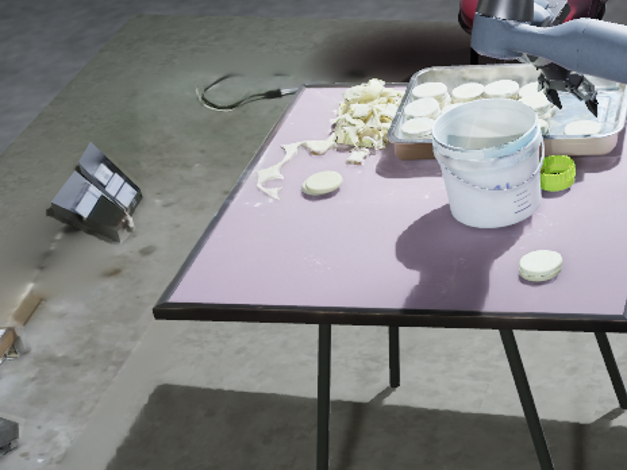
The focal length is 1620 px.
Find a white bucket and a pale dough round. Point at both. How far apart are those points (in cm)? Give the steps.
White bucket: pixel (499, 192), depth ≈ 296.4 cm
Pale dough round: pixel (318, 187), depth ≈ 321.2 cm
Difference across the image ≈ 34.9 cm
Depth difference = 321.2 − 296.4 = 24.8 cm
Straight-line distance = √(difference across the image² + depth difference²) = √(34.9² + 24.8²) = 42.8 cm
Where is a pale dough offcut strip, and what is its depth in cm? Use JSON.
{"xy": [331, 143], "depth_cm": 337.1}
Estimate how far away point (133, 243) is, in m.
4.529
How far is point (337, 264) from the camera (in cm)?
299.4
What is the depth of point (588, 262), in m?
2.877
